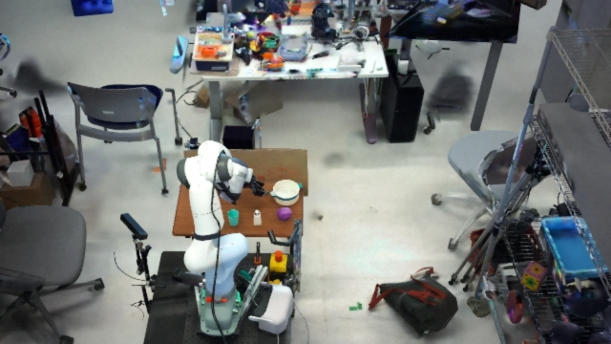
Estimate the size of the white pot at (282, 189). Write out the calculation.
True size ≈ 13.3 cm
Opposite edges: (273, 187), (298, 197)
Apparent size = sqrt((298 - 273)^2 + (197 - 187)^2) = 27 px
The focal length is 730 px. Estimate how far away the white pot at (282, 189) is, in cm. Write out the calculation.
Distance = focal length * true size / apparent size = 730 * 13.3 / 27 = 359.6 cm
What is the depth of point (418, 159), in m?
4.86
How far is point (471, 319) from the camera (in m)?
3.94
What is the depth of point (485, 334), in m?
3.87
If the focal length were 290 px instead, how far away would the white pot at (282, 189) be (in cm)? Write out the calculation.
Distance = focal length * true size / apparent size = 290 * 13.3 / 27 = 142.9 cm
